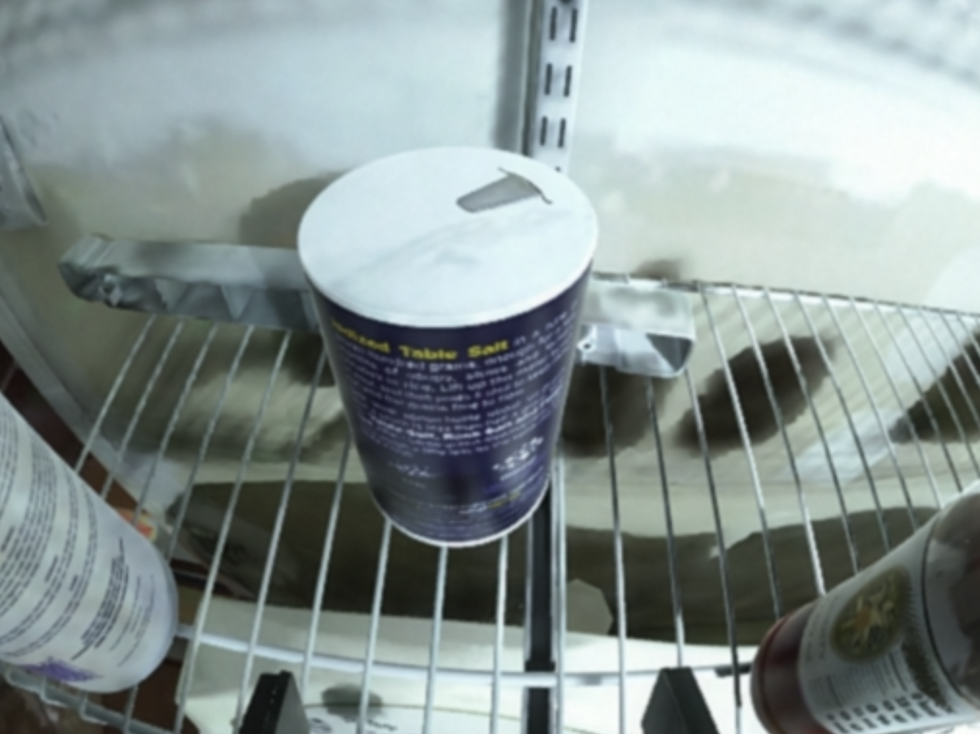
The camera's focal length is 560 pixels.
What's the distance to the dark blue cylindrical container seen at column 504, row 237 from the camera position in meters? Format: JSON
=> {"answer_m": 0.146}
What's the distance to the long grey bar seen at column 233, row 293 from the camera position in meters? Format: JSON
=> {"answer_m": 0.309}
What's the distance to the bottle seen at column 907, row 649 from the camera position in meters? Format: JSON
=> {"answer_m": 0.096}
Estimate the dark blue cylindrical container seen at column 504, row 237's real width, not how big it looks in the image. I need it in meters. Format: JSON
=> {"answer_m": 0.076}
